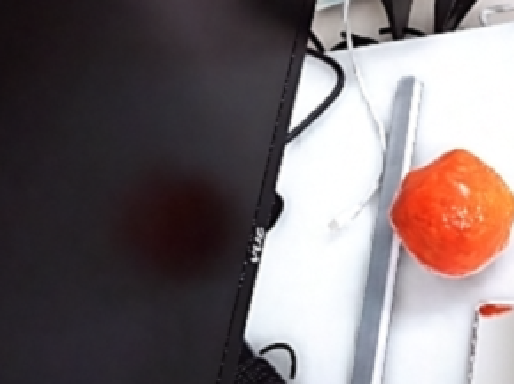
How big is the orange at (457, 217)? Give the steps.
True size ≈ 6.9 cm
Edge pixels: (416, 168), (493, 259)
Size in the image = √((493 - 416)² + (259 - 168)²) = 119 px
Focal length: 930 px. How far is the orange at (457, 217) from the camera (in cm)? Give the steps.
Distance = focal length × true size / size in the image = 930 × 6.9 / 119 = 53.9 cm
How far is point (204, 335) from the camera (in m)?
0.491
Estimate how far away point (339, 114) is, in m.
0.700
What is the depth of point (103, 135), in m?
0.434
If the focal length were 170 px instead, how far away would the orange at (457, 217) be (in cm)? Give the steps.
Distance = focal length × true size / size in the image = 170 × 6.9 / 119 = 9.9 cm
